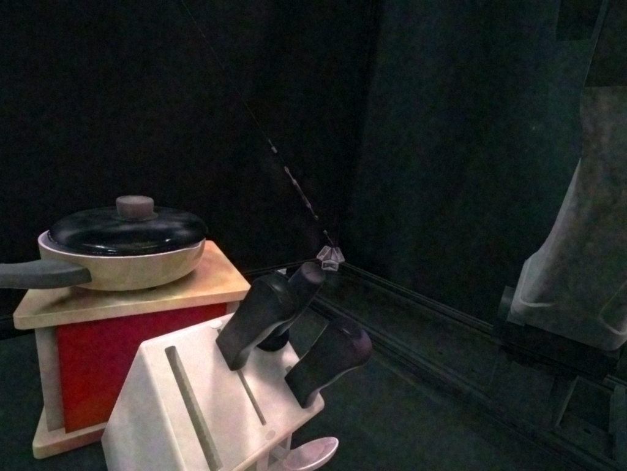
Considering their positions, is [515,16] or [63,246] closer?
[63,246]

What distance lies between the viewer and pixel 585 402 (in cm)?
33.5

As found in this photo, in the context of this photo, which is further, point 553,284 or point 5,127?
point 5,127

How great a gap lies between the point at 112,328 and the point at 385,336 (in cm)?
30.1

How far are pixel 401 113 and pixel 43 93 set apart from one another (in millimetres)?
493

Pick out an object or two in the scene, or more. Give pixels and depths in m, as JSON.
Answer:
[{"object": "toy spoon", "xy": [305, 454], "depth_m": 0.159}, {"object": "toy black lid", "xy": [82, 228], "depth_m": 0.213}, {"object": "toy kitchen knife", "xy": [259, 318], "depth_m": 0.121}]

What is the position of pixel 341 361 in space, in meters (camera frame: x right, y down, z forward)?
(0.011, 0.051, 0.120)

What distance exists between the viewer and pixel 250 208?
511mm

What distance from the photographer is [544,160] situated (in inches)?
17.08

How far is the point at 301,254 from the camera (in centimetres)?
63.3

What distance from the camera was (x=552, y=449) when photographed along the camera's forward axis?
254 mm

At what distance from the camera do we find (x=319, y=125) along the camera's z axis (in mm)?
571

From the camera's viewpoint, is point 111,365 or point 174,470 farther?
point 111,365

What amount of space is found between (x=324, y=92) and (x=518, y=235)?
0.410 m

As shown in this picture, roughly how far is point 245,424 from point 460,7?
23.08 inches

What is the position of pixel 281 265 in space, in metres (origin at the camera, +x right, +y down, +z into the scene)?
(-0.063, 0.059, 0.579)

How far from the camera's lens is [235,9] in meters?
0.411

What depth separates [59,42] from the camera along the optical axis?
0.992 feet
